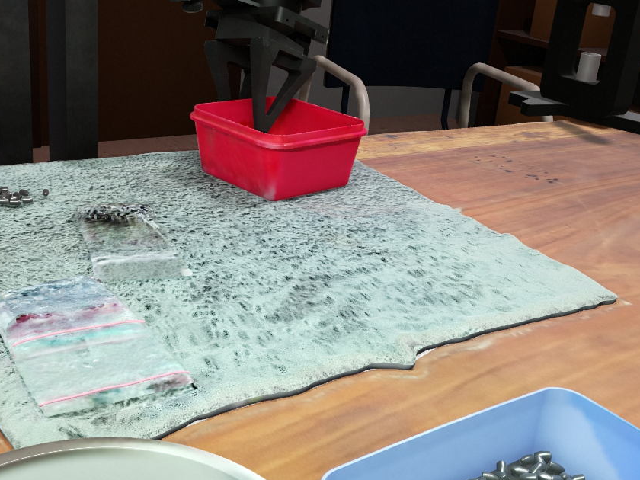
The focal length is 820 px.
From the viewpoint of this photo, the red tray near (309, 130) is 746 mm away.
Of the armchair near (366, 32) and the spot at pixel (283, 64), the lower depth value goes to the spot at pixel (283, 64).
The image puts the spot at pixel (489, 459) at a depth of 340 mm.
The spot at pixel (561, 78) appears at a camera distance of 1109 mm.
The camera's distance to the spot at pixel (250, 339) comes out to 451 mm.
